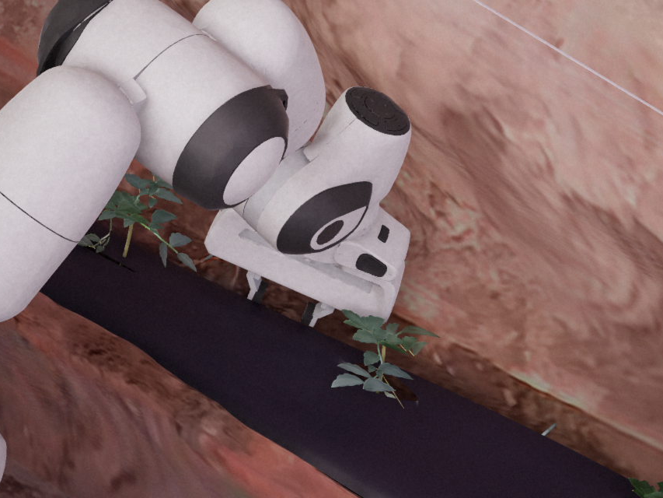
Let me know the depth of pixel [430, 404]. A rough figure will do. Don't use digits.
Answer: Two hundred thirty-eight centimetres
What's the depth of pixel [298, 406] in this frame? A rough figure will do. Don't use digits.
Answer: Two hundred thirty-five centimetres
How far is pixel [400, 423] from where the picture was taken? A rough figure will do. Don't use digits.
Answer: Two hundred thirty-seven centimetres
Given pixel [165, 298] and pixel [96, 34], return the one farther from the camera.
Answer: Pixel [165, 298]
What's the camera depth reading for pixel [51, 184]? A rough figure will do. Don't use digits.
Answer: One hundred seventy-three centimetres
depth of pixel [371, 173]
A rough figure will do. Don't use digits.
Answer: Two hundred twenty-three centimetres
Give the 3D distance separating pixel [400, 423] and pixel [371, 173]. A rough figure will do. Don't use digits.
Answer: Twenty-eight centimetres
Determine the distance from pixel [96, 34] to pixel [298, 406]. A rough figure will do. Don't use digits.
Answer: Sixty-four centimetres
